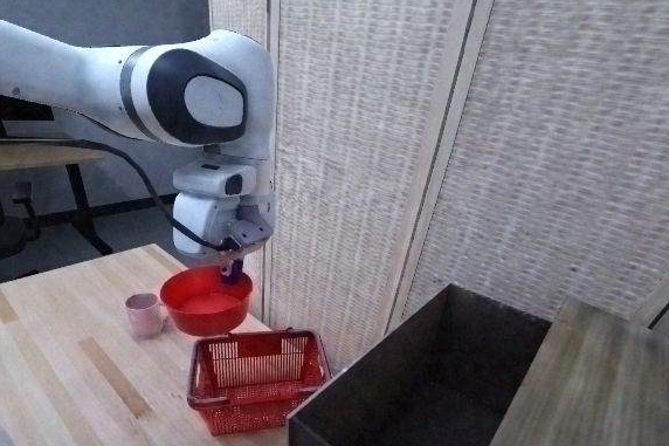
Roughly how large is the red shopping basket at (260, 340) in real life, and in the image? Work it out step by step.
Actual size ≈ 27.6 cm
Edge pixels: (187, 388), (329, 369)
Apparent size = √((329 - 187)² + (388 - 369)²) = 143 px
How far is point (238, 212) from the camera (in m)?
0.469
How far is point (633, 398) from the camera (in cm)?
33.2
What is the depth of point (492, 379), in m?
0.556
